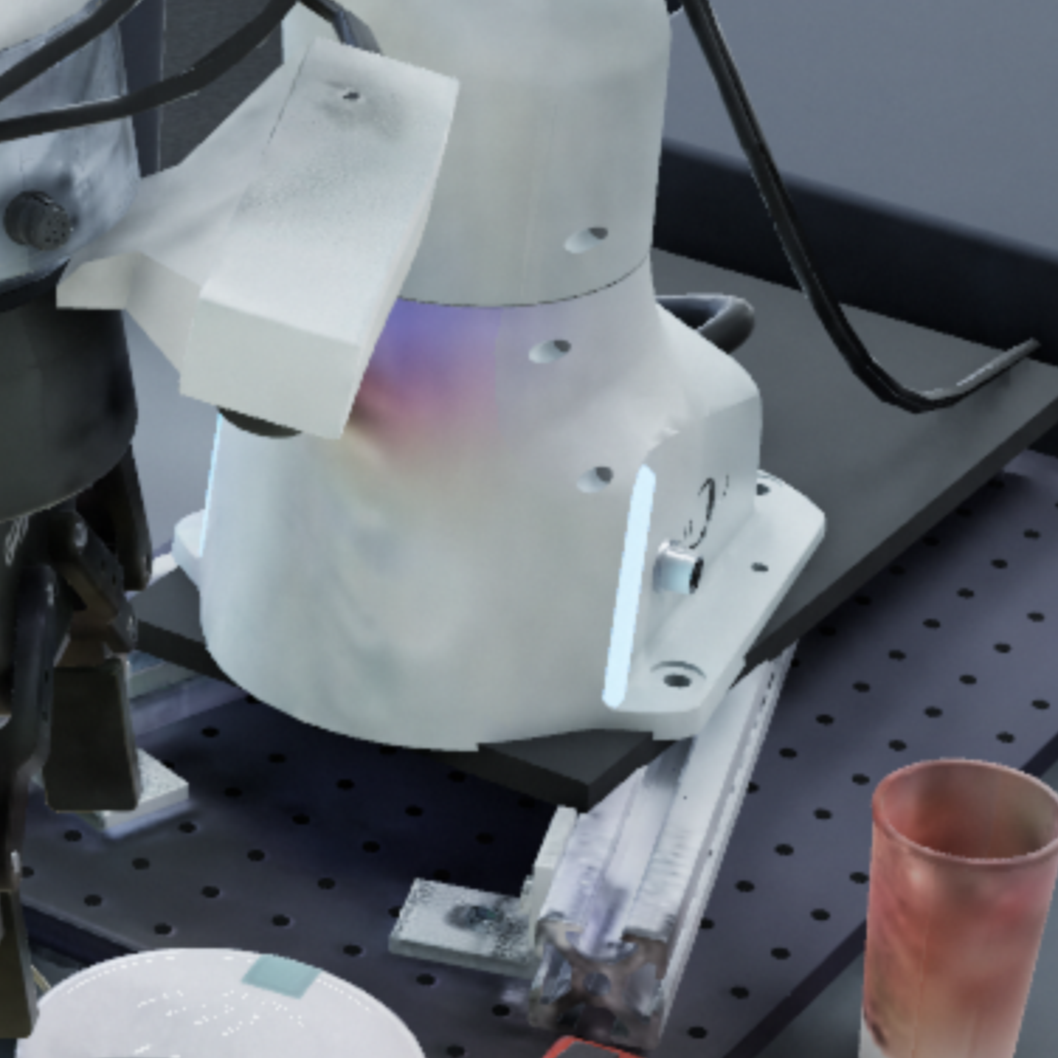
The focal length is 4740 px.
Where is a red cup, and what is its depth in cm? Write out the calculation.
Position in the image: (963, 986)
Endpoints: (866, 930), (1040, 940)
Size in pixels = sqrt((1040 - 866)^2 + (940 - 930)^2) = 174 px
Real size: about 4.8 cm
Distance from the camera = focal length * real size / size in pixels = 4740 * 4.8 / 174 = 130.8 cm
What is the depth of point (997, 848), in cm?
136.1
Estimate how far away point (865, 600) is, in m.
1.59
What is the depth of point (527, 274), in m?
1.36
